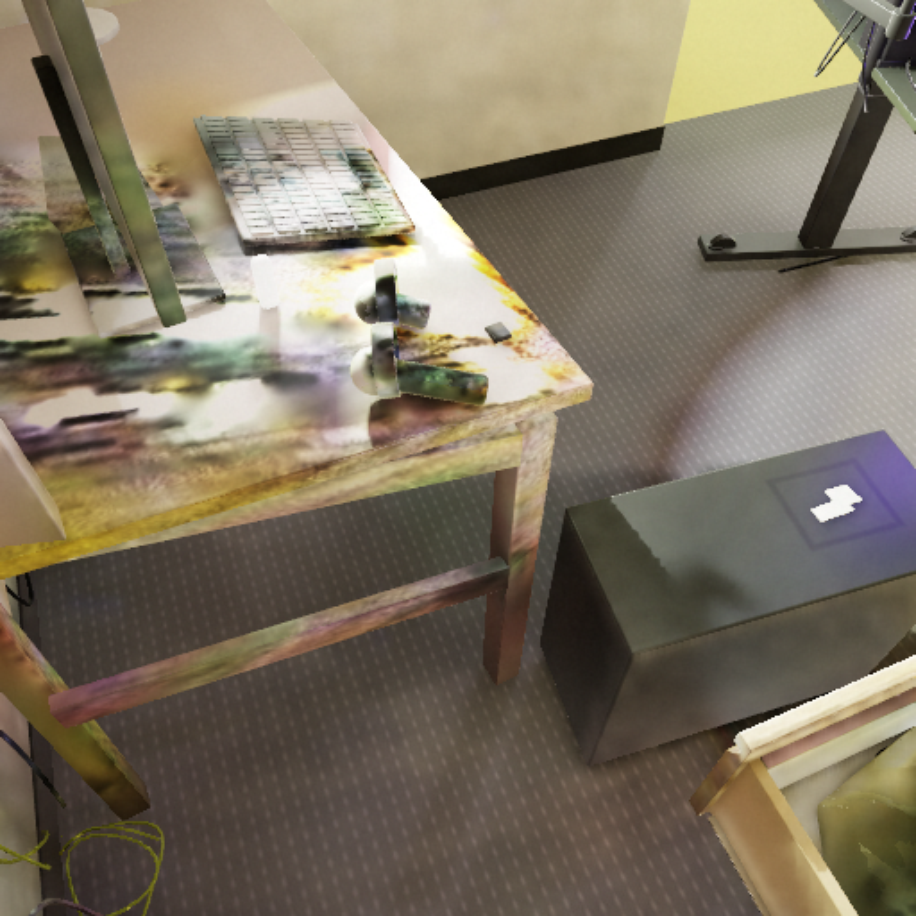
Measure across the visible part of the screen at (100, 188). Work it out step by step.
Actual size ≈ 32.0 cm
Endpoints: (37, 57), (167, 327)
Size in the image = sqrt((167 - 37)^2 + (327 - 57)^2) = 300 px
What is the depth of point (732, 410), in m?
1.946
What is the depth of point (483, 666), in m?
1.549
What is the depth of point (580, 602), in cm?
124.2
